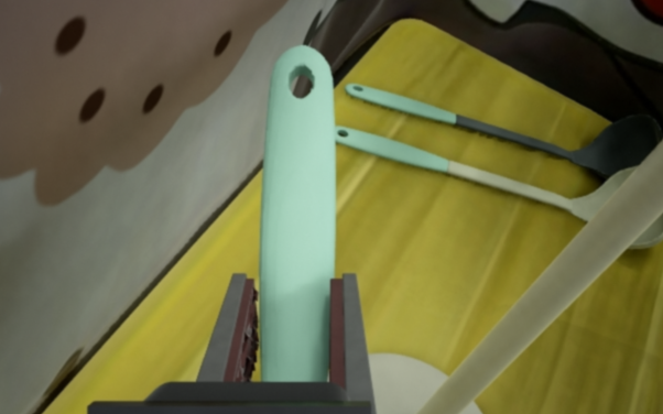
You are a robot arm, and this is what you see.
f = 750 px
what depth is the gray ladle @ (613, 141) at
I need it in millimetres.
~772 mm

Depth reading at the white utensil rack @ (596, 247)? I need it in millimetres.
~312 mm

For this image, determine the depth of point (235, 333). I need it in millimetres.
~164 mm

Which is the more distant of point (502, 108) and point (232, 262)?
point (502, 108)

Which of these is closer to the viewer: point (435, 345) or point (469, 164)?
point (435, 345)

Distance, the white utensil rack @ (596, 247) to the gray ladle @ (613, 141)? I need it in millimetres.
~502 mm

